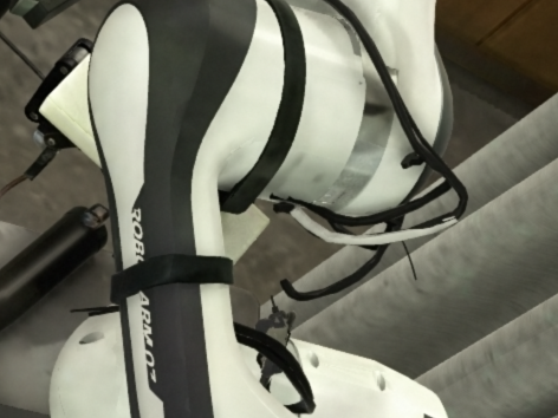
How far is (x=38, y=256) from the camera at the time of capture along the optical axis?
1626mm

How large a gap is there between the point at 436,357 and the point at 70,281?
1.891 ft

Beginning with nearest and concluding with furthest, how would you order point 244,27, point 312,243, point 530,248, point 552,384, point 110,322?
point 244,27 → point 110,322 → point 552,384 → point 530,248 → point 312,243

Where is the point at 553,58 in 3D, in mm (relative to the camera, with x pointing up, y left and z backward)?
(225, -410, -3115)

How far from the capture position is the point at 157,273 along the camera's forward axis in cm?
94.1

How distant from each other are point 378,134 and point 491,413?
0.88 m

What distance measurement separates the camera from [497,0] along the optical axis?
3.04 meters

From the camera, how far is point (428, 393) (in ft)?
4.19

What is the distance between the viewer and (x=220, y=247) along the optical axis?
0.95 m

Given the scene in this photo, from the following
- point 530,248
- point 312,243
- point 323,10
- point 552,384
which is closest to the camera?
point 323,10

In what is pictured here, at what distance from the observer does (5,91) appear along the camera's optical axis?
2.84 metres

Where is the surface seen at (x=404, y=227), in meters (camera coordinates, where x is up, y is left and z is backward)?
(-0.018, -0.126, -2.081)

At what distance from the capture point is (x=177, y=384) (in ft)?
3.06

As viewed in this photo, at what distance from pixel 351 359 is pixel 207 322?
1.069ft

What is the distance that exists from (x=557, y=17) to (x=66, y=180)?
765 mm

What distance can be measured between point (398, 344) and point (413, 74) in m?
1.12

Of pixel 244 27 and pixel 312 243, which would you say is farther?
pixel 312 243

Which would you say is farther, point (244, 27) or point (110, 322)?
point (110, 322)

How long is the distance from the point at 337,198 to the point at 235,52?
101 mm

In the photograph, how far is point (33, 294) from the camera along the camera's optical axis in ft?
5.30

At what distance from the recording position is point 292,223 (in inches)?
117.19

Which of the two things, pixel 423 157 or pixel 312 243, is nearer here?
pixel 423 157

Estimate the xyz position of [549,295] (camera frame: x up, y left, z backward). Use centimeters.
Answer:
(-8.4, -26.0, -200.6)
